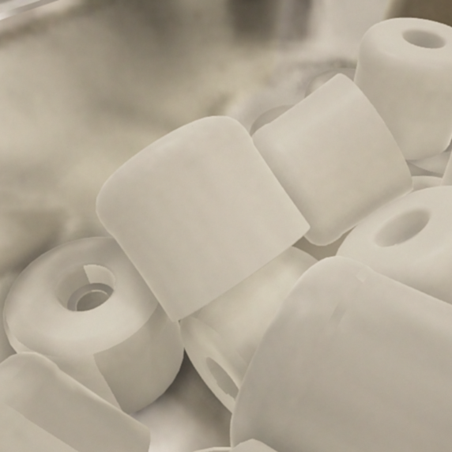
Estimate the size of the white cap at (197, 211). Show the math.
Physical size ≈ 5.2 cm
Edges: (128, 258), (267, 165)
Size in pixels = √((267 - 128)² + (258 - 165)²) = 167 px
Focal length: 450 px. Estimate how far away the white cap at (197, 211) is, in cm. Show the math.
Distance = focal length · physical size / size in pixels = 450 · 5.2 / 167 = 14.0 cm
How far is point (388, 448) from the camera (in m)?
0.084
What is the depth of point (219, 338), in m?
0.146
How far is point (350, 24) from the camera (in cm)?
27.8
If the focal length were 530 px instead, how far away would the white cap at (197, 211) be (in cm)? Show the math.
Distance = focal length · physical size / size in pixels = 530 · 5.2 / 167 = 16.5 cm
